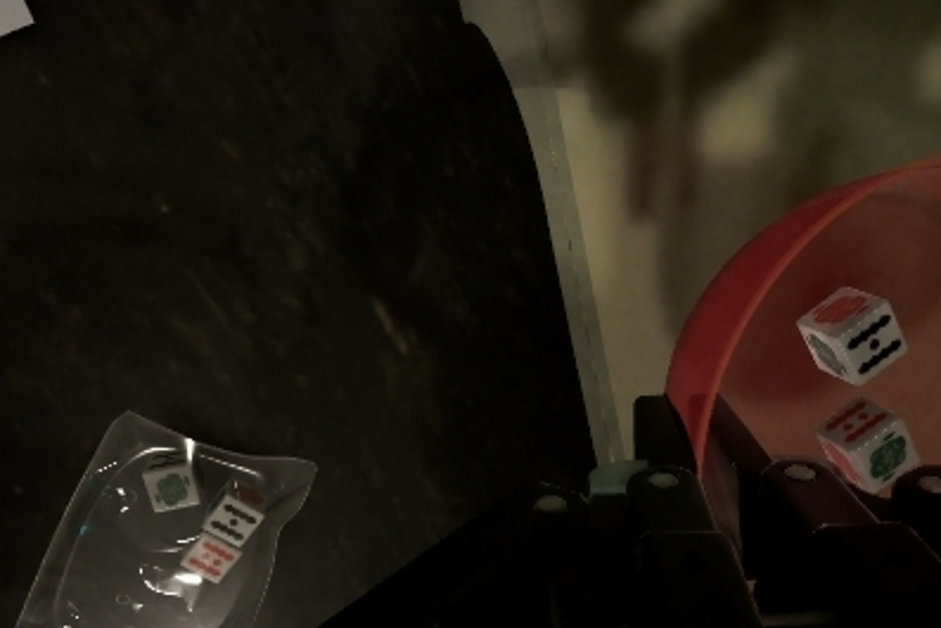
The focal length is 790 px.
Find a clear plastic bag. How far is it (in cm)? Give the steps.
Pixel: (186, 536)
Endpoints: (54, 530), (257, 610)
Size in the image = √((257 − 54)² + (610 − 530)²) = 218 px
Physical size ≈ 7.5 cm
Depth = focal length × physical size ÷ size in the image = 790 × 7.5 ÷ 218 = 27.2 cm
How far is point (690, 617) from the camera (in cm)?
8.6
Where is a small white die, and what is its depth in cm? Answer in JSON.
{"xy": [871, 451], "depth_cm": 19.4}
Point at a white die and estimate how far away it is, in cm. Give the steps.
Pixel: (840, 335)
Endpoints: (815, 363), (891, 307)
Size in the image = √((891 − 815)² + (363 − 307)²) = 94 px
Physical size ≈ 2.3 cm
Depth = focal length × physical size ÷ size in the image = 790 × 2.3 ÷ 94 = 19.3 cm
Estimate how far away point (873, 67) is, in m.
0.21
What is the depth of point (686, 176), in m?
0.20
